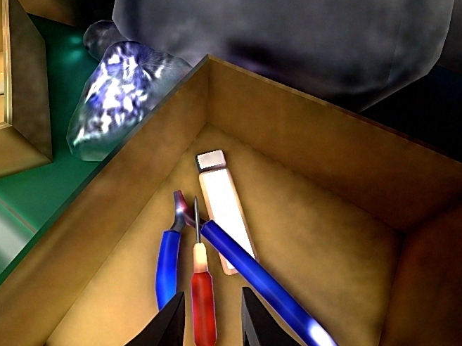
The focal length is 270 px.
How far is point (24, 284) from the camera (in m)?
0.13
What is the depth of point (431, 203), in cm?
17.3
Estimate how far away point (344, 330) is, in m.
0.17
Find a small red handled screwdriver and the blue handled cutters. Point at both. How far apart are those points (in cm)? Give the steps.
Small red handled screwdriver: pixel (199, 277), depth ≈ 16.4 cm
Blue handled cutters: pixel (299, 327), depth ≈ 15.0 cm
Gap across the image ≈ 6.2 cm
Depth gap = 16.4 − 15.0 = 1.4 cm
Total distance = √(gap across the image² + depth gap²) = √(6.2² + 1.4²) = 6.4 cm
